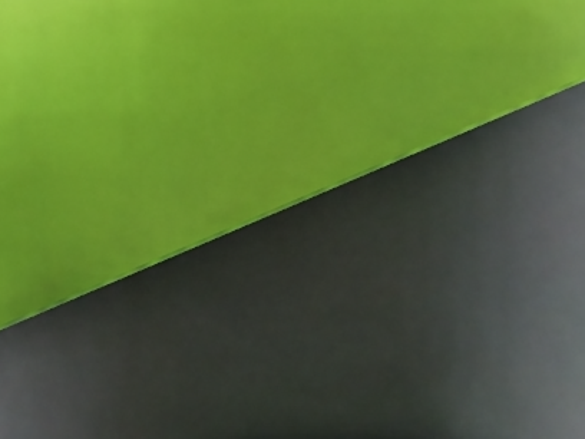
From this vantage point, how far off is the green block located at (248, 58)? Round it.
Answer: Roughly 0.07 meters.
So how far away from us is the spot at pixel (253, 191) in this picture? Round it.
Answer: It's roughly 0.07 meters from the lens.
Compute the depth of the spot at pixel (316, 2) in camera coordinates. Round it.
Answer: Its depth is about 0.07 meters.
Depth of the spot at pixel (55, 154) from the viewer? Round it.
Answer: The camera is 0.07 meters from the spot at pixel (55, 154).
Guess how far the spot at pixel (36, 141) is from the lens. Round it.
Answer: 0.07 meters.
